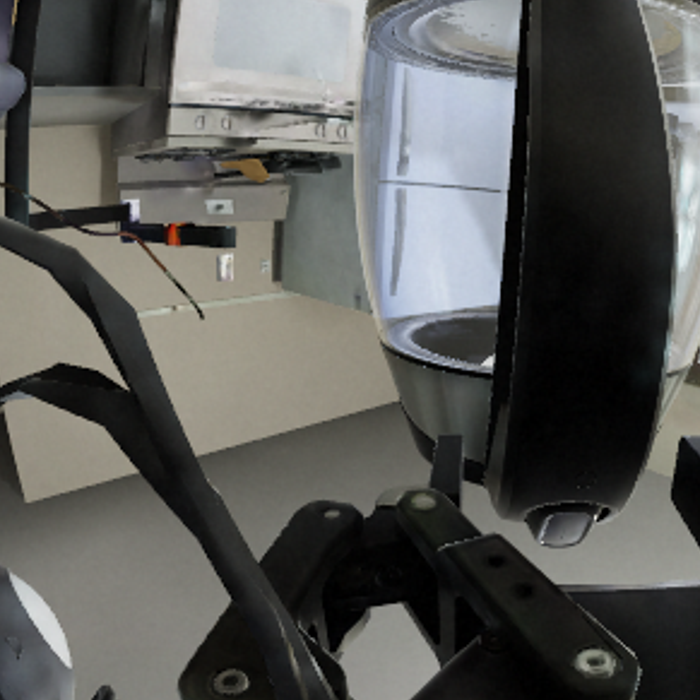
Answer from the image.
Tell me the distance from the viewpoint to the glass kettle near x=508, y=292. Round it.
0.16 metres
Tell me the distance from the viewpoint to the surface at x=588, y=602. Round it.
0.09 metres
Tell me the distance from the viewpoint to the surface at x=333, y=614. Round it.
0.12 metres
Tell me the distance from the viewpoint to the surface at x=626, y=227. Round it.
0.10 metres
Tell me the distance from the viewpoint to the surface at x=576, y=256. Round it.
0.10 metres
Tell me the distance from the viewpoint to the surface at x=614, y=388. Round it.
0.11 metres
